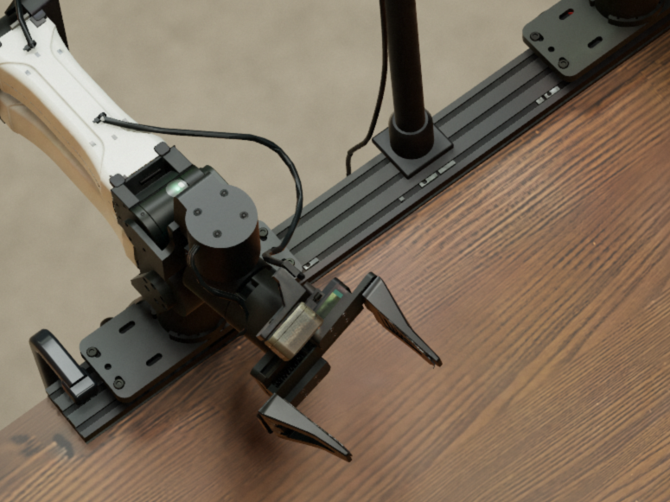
Q1. The spot at (x=559, y=188) and the spot at (x=198, y=234): which one is nearer to the camera?
A1. The spot at (x=198, y=234).

Q2. If you measured straight from the spot at (x=559, y=188) to the spot at (x=73, y=498) with a ruler, what would you get?
A2. 0.52 m.

Q3. Can you tell how far the spot at (x=246, y=447) is from the camera?
A3. 2.42 m.

